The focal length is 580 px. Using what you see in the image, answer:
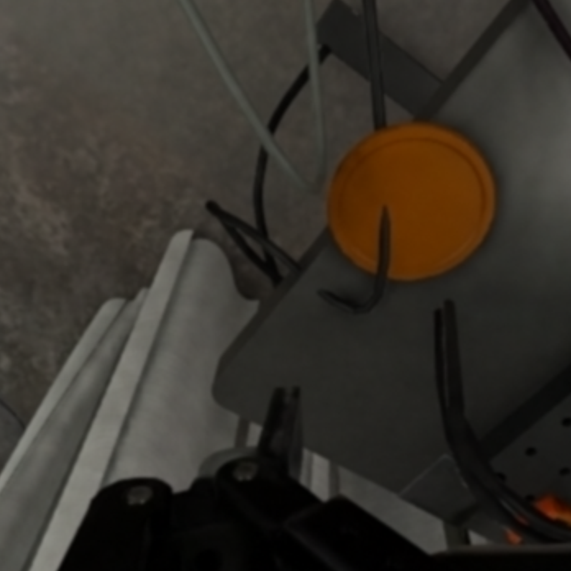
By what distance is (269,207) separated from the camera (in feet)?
3.82

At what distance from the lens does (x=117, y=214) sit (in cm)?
119.7

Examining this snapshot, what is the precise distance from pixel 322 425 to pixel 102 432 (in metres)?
0.51

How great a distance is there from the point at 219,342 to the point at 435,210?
860 millimetres

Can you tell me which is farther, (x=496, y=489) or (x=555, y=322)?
(x=555, y=322)

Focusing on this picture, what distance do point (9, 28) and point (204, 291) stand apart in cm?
55.2

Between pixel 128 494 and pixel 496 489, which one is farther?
pixel 496 489

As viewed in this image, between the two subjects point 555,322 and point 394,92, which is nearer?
point 555,322

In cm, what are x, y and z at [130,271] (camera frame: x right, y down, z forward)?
(-32.0, -3.1, 126.4)

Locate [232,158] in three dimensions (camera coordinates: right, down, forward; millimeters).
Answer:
(-97, -242, 1119)

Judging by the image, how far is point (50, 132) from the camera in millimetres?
1120

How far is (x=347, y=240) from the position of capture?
0.799ft

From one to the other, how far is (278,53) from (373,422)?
855 millimetres

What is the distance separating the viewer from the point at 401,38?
0.99 meters

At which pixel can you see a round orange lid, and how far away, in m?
(425, 202), 0.232 m

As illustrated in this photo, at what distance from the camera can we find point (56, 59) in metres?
1.05

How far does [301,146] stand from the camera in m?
1.10

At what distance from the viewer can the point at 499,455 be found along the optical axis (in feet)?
0.96
